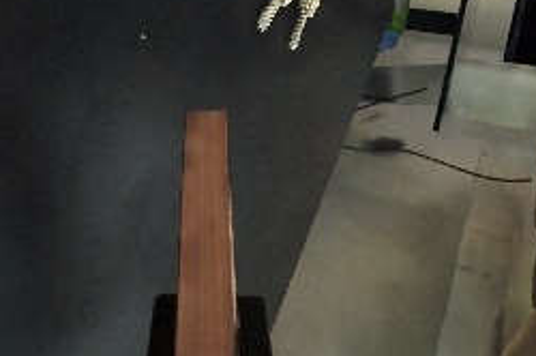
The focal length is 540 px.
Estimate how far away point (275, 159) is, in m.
0.489
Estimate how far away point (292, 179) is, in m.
0.549
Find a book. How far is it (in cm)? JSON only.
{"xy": [206, 153], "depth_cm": 17.3}
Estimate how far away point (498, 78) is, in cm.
89.9
